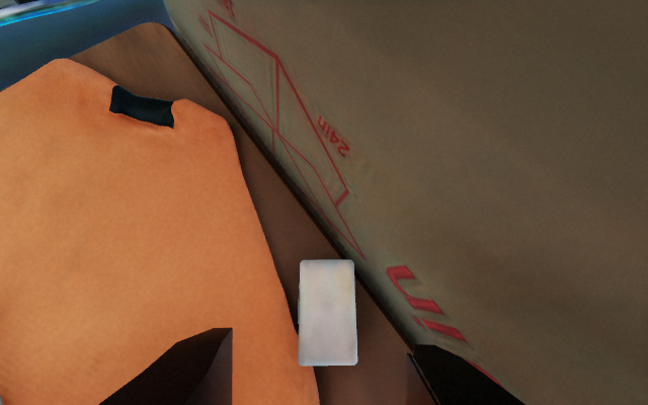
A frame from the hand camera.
how far left-right is the surface at <278, 125> relative to the hand
(Unit: cm) left: 1.8 cm
If you want to line up with the surface at <290, 290>, is it a left or a right move? left
Give the straight-line distance between the surface at <323, 97> and the tool tip. (Unit: cm) approximately 7.3 cm
vertical gripper-frame offset to the surface at <278, 125>? (Unit: cm) up: 7.4 cm
